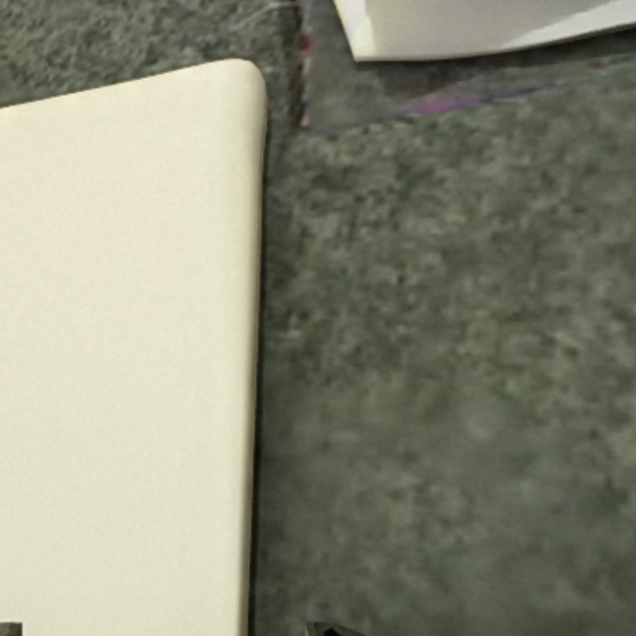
- Find the depth of point (x=21, y=316). I need it in metres. Round it.
- Around 0.21 m
- Please estimate how far point (x=45, y=425) lies from point (x=229, y=78). I need it in metres. Round it.
- Around 0.08 m
- Point (x=64, y=467) — depth in metres? Round it.
- Around 0.19 m
- Please report the distance between the lens and point (x=229, y=78). I need it in metres. Round it.
- Around 0.21 m
- How far away does point (x=14, y=460) sit from the point where this was shot in metres? Round it.
- Around 0.20 m
- From the camera, how far is point (x=354, y=635) in metres? Round it.
- Around 0.14 m
